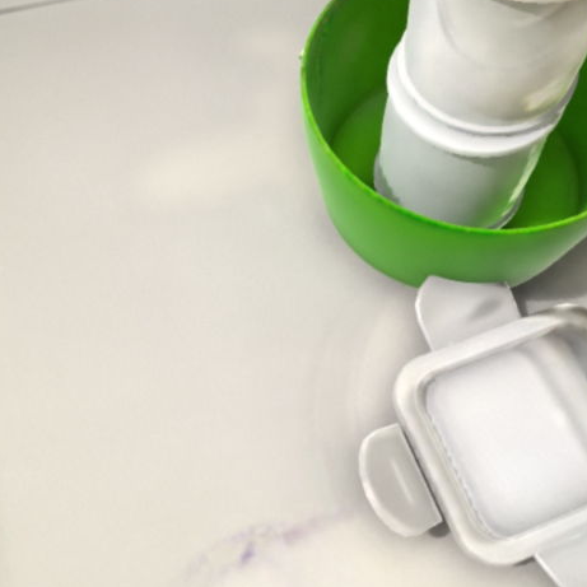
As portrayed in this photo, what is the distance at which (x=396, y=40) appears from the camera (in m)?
0.251

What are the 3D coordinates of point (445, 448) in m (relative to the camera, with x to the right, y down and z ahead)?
(0.043, 0.044, 0.208)

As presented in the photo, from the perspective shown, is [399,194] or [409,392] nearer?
[409,392]

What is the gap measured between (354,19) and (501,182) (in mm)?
70

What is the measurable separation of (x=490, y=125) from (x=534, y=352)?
6.9 centimetres

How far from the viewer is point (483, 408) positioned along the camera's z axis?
8.39 inches

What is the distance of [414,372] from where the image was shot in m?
0.213

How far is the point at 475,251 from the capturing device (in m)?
0.193

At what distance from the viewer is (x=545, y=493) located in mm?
202

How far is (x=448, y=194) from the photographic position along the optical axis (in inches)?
8.46

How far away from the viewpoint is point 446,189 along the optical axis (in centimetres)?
21.3

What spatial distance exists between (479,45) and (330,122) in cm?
8.2

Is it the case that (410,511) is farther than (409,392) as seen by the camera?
No

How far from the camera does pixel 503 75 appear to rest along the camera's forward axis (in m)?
0.178

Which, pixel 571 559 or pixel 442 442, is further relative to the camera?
pixel 442 442

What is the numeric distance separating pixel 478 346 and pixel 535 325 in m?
0.019

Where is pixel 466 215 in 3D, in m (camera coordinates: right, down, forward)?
(0.052, -0.023, 0.224)
